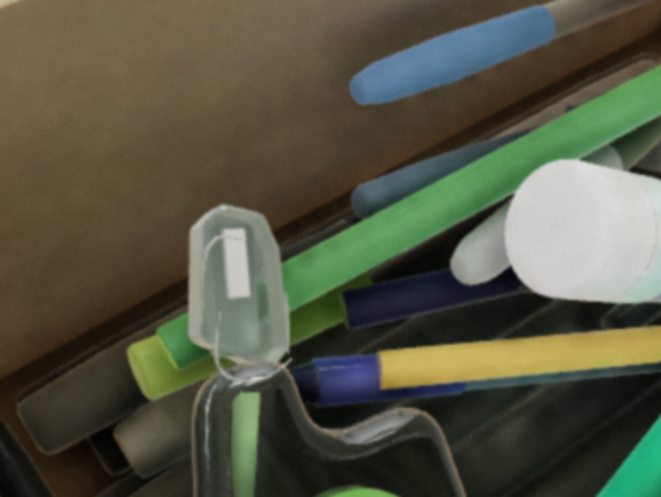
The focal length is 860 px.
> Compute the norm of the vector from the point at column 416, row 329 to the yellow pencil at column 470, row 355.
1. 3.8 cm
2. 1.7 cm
1
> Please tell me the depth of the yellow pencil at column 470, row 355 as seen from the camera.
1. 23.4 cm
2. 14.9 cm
2
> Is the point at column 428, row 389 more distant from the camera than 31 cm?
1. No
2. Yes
1
